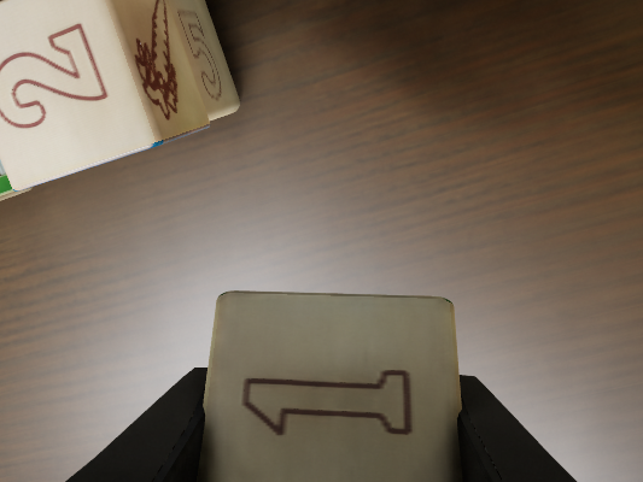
Find the distance between the number cube seen at (x=82, y=59) and the camera. Answer in inches. Format: JSON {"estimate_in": 4.5}
Find the distance between the point at (x=288, y=93) and the camera. Answer in inches. Format: JSON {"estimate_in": 6.7}
Find the distance between the point at (x=481, y=104) and the camera. Answer in inches. Format: JSON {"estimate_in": 6.5}
Find the distance between the point at (x=247, y=298) and the camera. Answer in inches. Format: JSON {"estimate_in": 3.5}
Find the distance between the point at (x=580, y=463) and the camera. Answer in inches. Format: JSON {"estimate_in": 7.3}
